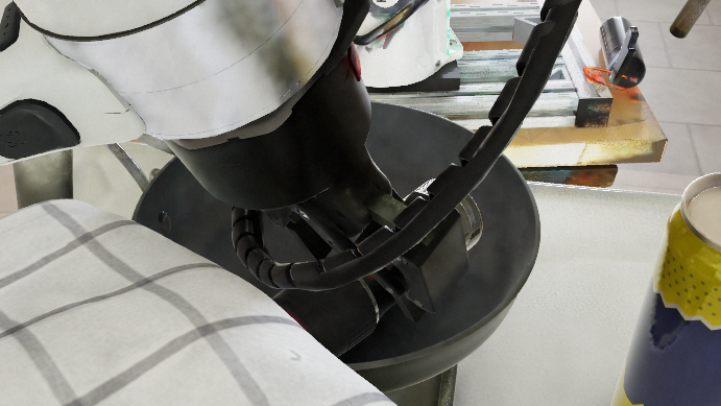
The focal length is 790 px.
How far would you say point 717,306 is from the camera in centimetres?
29.3

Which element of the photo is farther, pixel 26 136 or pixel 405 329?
pixel 405 329

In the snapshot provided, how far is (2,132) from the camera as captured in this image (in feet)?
0.809

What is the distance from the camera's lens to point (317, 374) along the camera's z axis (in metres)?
0.199

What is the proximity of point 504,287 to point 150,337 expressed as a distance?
23.4 centimetres

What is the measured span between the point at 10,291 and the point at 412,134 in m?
0.281

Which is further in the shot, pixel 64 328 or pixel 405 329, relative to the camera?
pixel 405 329

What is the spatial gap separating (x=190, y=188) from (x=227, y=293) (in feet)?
0.771

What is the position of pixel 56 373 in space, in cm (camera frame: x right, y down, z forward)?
(-7.5, 4.2, 19.7)

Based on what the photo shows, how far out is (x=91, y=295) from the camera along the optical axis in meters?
0.230

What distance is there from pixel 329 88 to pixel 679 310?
0.537 feet

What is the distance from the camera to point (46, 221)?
26.6 cm

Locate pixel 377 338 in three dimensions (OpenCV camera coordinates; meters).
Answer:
(0.008, 0.068, 0.394)

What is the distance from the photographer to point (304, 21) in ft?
0.754

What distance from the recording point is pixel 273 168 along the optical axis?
268mm

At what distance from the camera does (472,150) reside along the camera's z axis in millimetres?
238

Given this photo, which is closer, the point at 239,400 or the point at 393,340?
the point at 239,400
